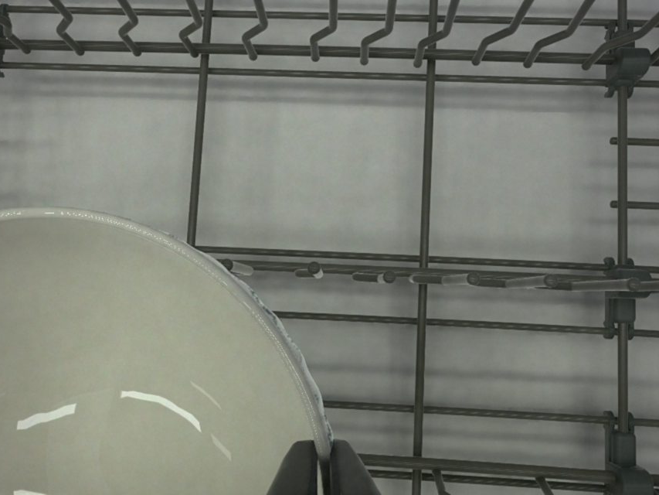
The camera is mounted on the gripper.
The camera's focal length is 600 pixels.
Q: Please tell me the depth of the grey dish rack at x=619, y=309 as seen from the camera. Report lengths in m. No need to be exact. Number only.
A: 0.26
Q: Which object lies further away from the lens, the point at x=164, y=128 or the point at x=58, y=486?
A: point at x=164, y=128
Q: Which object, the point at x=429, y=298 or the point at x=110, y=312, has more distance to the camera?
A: point at x=429, y=298
